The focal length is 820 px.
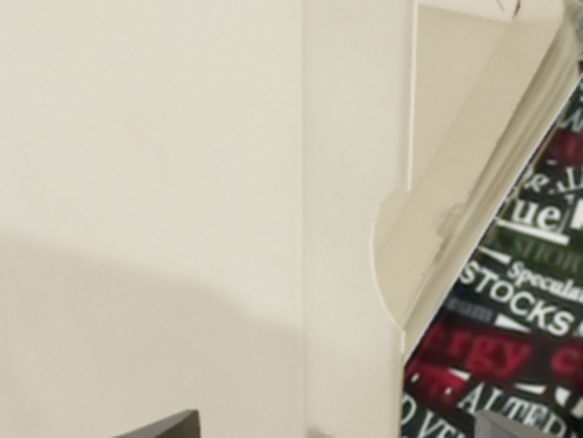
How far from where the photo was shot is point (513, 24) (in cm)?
58.0

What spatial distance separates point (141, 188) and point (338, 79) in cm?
9.2

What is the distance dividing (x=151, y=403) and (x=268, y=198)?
0.321ft

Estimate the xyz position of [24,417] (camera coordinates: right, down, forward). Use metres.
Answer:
(-0.111, 0.082, 0.345)

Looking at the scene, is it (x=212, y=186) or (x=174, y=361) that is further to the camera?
(x=174, y=361)

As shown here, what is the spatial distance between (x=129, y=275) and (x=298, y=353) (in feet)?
0.252

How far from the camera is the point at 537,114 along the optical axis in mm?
549

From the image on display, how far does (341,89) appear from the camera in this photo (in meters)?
0.161

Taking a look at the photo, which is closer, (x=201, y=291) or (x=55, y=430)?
(x=201, y=291)

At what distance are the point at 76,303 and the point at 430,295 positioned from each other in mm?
283

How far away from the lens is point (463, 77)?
57.2 centimetres

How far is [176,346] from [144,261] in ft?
0.087

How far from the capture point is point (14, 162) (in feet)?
0.981

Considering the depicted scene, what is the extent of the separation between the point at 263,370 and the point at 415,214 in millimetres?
331

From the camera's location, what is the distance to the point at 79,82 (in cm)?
25.1

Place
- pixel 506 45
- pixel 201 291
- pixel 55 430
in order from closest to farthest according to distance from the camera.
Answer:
pixel 201 291
pixel 55 430
pixel 506 45

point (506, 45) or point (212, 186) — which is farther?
point (506, 45)

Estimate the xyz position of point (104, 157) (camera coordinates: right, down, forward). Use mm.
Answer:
(-55, -18, 248)

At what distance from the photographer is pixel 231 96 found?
196 mm

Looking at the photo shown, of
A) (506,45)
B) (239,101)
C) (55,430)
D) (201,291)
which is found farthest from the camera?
(506,45)

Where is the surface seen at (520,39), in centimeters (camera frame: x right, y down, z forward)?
(15.9, -12.4, 56.5)

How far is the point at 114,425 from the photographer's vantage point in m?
0.281

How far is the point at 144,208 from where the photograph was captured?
23.7cm
